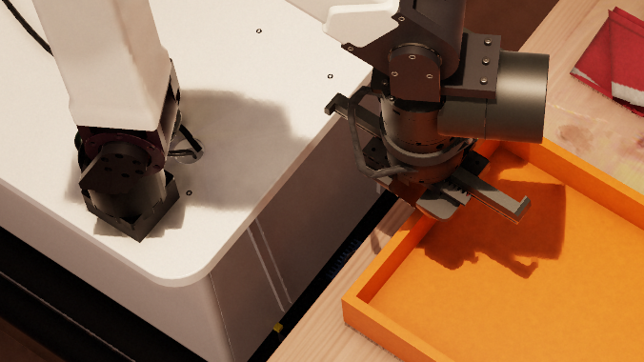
> What's the camera depth reading for the spot at pixel (241, 143)? No need to be exact. Reply in plain English.
1.3 meters, roughly.
> Relative to the camera, is the spot at pixel (462, 199) farther off than the spot at pixel (258, 272)? Return a boolean.
false
> Say which is more distant from the camera: the spot at pixel (444, 314) or the spot at pixel (324, 230). Reply in plain English.
That's the spot at pixel (324, 230).
> Give me the depth of the spot at pixel (358, 173). No need to be exact. Reply in plain English.
I'd say 1.9 meters.
> Estimate the distance from the camera to the spot at pixel (99, 104). No need to be exact. Reply in plain English.
Close to 1.1 meters.
> What's the spatial distance between the spot at pixel (462, 199) and the spot at pixel (358, 173)? No need to be exact. Reply in plain English.
0.7 meters
